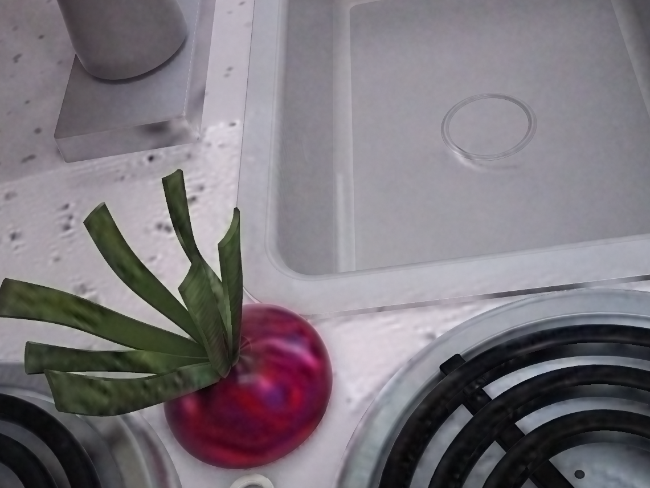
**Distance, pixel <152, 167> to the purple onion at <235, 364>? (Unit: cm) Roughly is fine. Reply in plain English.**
Taking depth into account, pixel <152, 167> and the purple onion at <235, 364> are 11 centimeters apart.

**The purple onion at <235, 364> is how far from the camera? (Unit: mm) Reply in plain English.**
The purple onion at <235, 364> lies at roughly 212 millimeters from the camera.

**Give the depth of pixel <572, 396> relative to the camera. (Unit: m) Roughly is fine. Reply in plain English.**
Pixel <572, 396> sits 0.19 meters from the camera.

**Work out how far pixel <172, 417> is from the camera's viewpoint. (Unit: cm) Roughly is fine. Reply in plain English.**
From the viewpoint of this photo, pixel <172, 417> is 22 centimeters away.

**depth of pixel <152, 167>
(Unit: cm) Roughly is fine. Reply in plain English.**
The depth of pixel <152, 167> is 29 centimeters.

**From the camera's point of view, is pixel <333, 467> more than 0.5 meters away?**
no

